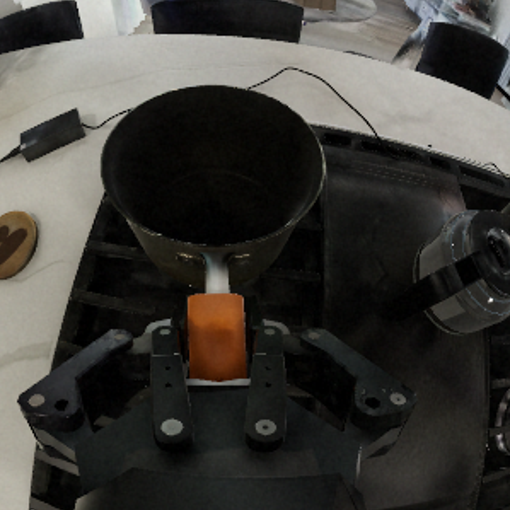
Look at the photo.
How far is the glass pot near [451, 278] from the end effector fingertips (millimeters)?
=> The glass pot near [451, 278] is 190 mm away.
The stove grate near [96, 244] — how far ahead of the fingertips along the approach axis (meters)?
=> 0.152 m in the pointing direction.
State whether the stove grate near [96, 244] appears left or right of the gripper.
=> Left!
